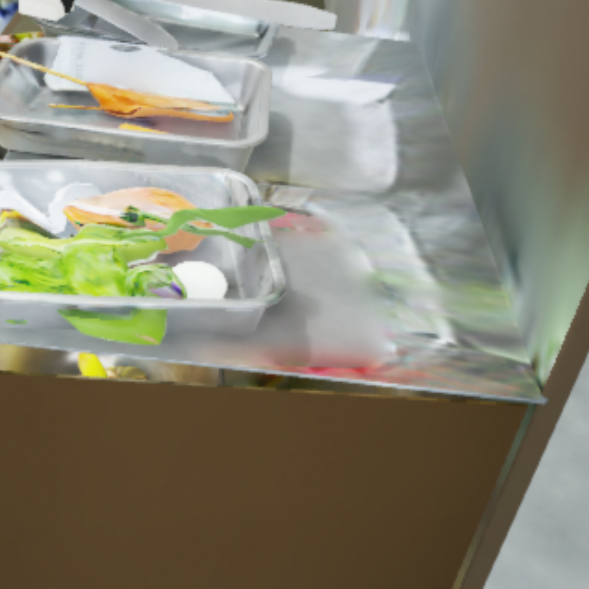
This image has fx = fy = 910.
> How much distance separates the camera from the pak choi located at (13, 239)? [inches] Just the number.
26.8
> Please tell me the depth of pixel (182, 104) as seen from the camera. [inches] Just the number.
37.3
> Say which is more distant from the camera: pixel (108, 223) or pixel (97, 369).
pixel (97, 369)
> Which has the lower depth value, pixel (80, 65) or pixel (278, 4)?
pixel (80, 65)
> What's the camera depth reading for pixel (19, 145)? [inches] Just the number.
33.3
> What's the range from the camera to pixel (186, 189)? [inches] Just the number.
31.2
